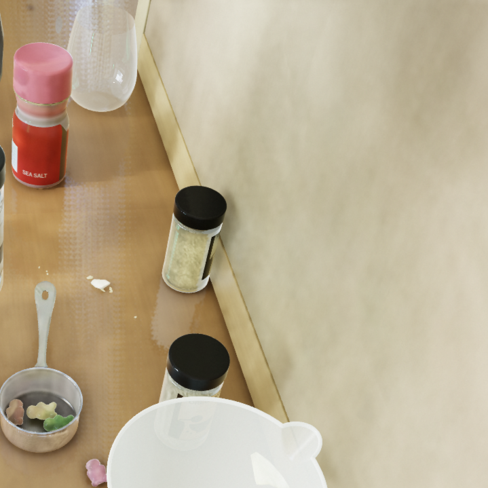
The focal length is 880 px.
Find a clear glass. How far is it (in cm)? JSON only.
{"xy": [102, 88], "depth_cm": 92.3}
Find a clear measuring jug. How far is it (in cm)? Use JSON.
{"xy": [202, 473], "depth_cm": 61.4}
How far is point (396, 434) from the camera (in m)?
0.515
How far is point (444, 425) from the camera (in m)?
0.469
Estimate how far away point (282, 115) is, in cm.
65.3
